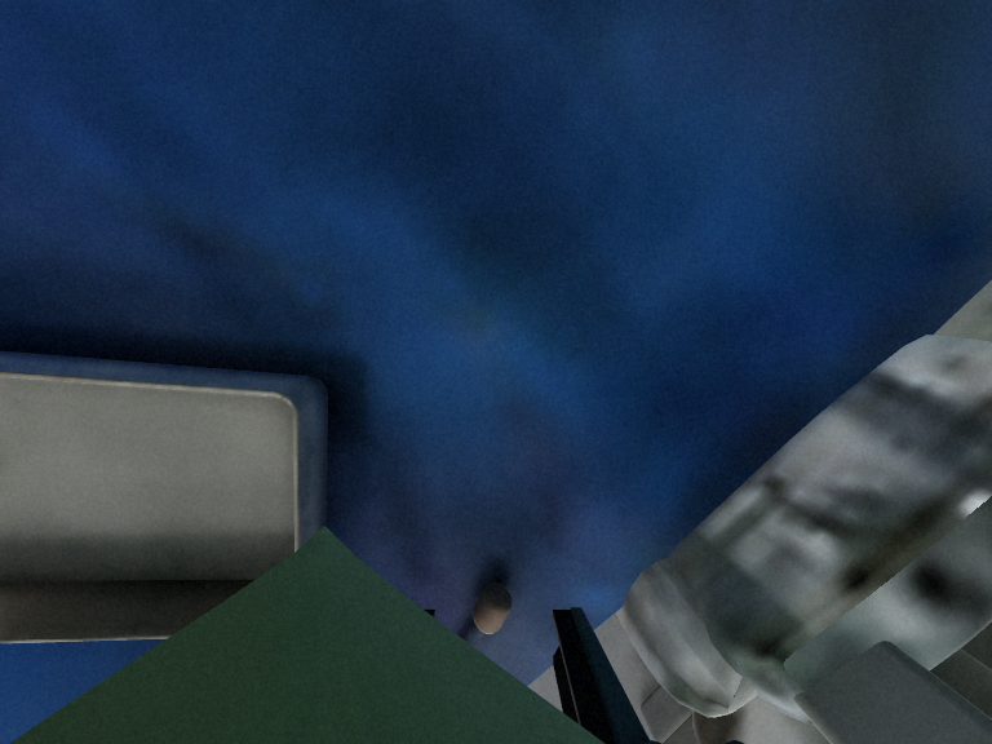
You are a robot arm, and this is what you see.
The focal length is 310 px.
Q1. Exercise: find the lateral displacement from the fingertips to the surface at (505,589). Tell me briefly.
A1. Around 0.5cm to the right.

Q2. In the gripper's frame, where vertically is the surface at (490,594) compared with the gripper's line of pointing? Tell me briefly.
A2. 1.0cm up in the tool frame.

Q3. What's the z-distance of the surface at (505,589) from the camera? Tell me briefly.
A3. Close to 14.0cm.

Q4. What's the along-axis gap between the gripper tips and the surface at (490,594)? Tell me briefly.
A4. Around 0.7cm to go.

